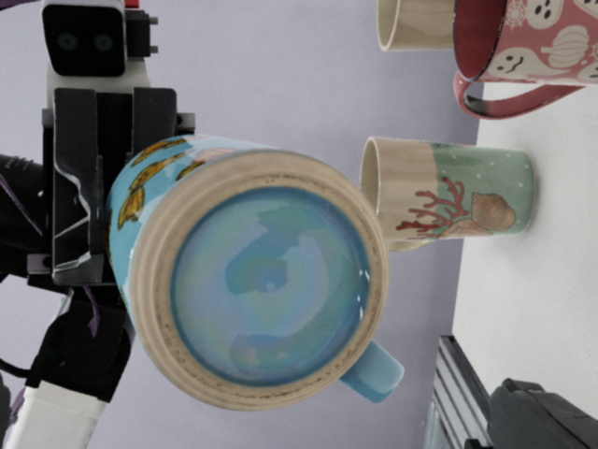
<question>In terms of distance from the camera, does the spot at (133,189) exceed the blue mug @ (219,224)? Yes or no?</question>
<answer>yes</answer>
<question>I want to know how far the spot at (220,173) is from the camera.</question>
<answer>about 0.195 meters</answer>
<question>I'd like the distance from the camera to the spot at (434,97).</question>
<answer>about 0.739 meters</answer>
